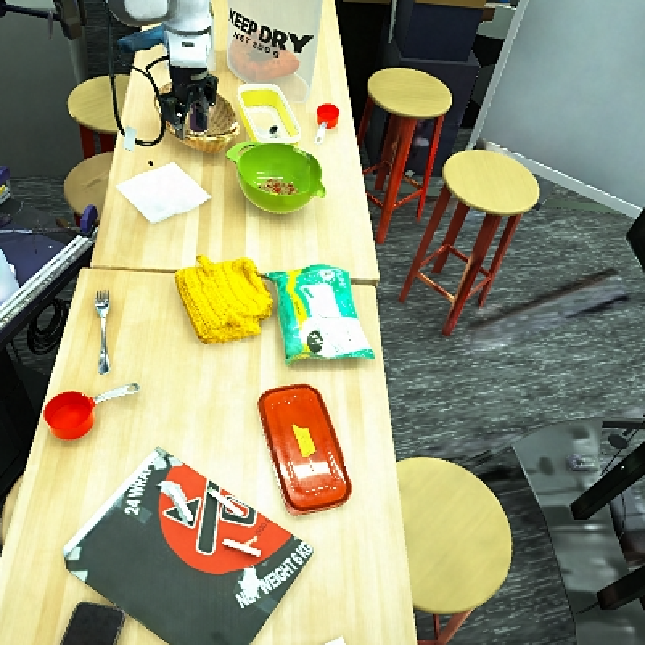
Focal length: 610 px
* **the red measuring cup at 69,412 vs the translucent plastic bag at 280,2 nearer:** red measuring cup
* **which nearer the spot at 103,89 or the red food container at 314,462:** red food container at 314,462
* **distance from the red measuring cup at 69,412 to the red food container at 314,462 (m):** 0.42
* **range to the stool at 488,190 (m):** 2.11
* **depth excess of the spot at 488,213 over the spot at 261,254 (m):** 0.73
